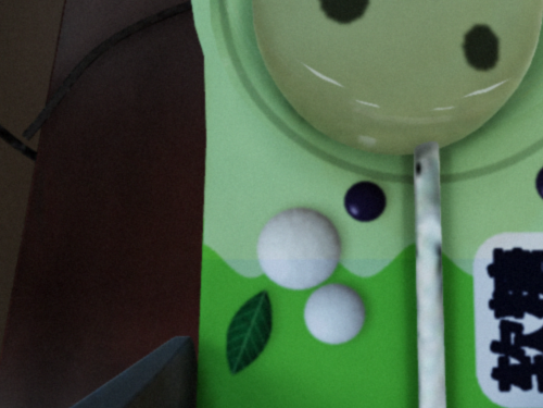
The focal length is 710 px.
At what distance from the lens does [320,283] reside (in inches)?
4.58

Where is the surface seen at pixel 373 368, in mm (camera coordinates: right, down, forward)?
(16, 26, 111)

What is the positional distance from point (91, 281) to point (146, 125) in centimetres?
6.9

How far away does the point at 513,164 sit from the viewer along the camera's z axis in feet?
0.385

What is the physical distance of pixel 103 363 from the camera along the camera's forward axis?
28.8 cm

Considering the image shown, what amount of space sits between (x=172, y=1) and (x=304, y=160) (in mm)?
229

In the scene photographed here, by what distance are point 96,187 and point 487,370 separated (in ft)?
0.756

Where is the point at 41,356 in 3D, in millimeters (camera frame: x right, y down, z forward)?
(-91, 61, 292)

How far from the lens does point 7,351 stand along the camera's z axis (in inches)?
11.61

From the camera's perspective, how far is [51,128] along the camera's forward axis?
0.321m

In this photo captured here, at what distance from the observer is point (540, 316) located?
110 millimetres

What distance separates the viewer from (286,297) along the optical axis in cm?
11.6

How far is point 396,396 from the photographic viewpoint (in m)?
0.109

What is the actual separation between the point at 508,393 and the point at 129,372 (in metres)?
0.058
